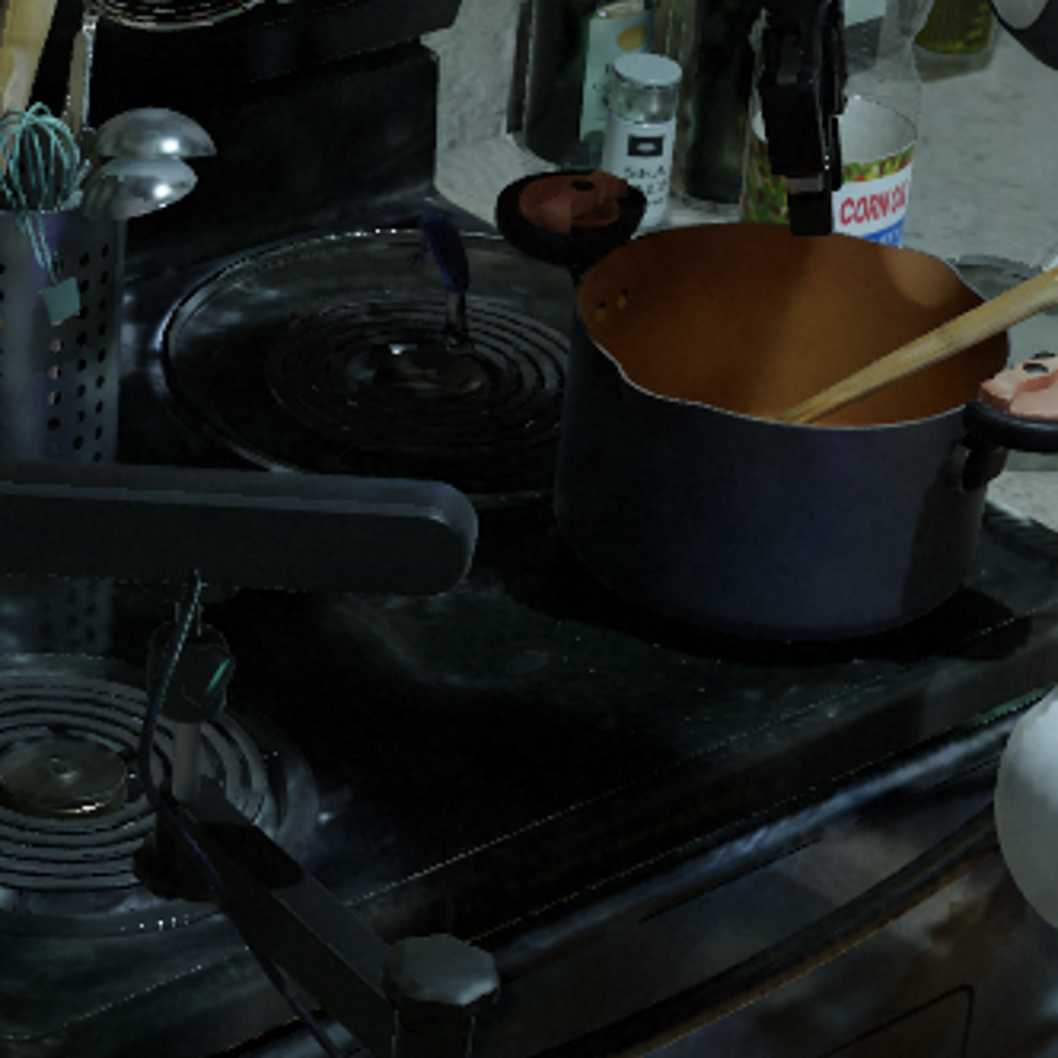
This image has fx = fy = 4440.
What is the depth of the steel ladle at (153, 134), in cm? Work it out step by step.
Real size: about 5.7 cm
Edge pixels: (89, 143), (203, 128)
Size in pixels = sqrt((203 - 89)^2 + (143 - 128)^2) = 115 px
Depth = focal length * real size / size in pixels = 4440 * 5.7 / 115 = 220.1 cm
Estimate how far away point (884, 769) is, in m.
2.23
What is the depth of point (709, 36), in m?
2.75
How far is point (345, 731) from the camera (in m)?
2.15
